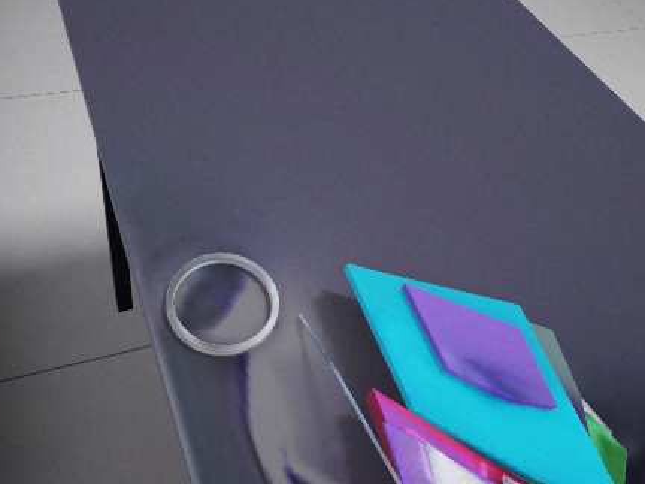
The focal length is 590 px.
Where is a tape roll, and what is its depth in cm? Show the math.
Pixel: (260, 336)
Edges: (166, 304), (279, 304)
Apparent span = 279 - 166 = 113 px
Real span ≈ 8.6 cm
Depth = focal length × real span / apparent span = 590 × 8.6 / 113 = 44.9 cm
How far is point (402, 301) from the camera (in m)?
0.432
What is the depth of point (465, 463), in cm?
36.8
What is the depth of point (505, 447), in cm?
37.3
